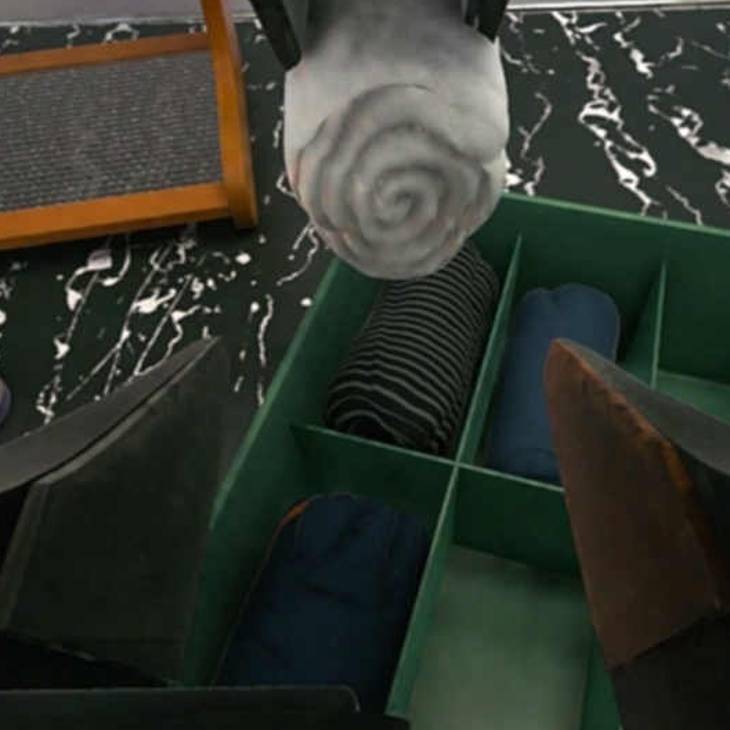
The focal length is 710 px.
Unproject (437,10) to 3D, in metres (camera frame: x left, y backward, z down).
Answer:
(-0.014, -0.133, -0.068)

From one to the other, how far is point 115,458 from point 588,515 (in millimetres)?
80

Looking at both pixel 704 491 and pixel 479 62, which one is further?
pixel 479 62

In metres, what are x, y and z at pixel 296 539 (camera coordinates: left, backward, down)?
(0.022, -0.229, 0.055)

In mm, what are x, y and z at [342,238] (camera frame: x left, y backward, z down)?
(5, -161, -29)

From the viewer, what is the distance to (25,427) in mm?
336

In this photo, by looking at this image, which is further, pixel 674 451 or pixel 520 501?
pixel 520 501

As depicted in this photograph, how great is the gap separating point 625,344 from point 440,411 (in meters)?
0.121

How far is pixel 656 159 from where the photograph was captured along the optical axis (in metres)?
0.422

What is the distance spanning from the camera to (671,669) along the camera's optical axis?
95 mm

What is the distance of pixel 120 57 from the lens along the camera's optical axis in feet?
1.560

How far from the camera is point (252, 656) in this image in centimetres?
21.0

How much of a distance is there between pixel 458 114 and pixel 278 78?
0.404m

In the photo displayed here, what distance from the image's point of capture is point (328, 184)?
0.143 m

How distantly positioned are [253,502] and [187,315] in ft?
0.537

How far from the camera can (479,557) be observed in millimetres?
283

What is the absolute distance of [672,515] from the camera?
0.284 ft

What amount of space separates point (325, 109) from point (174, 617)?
94mm

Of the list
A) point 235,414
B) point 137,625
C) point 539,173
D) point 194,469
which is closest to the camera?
point 137,625

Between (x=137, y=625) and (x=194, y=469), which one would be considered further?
(x=194, y=469)

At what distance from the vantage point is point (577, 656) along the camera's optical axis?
0.259 meters

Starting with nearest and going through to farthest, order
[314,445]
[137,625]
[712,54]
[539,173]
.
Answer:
[137,625]
[314,445]
[539,173]
[712,54]

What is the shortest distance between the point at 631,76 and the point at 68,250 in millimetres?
380
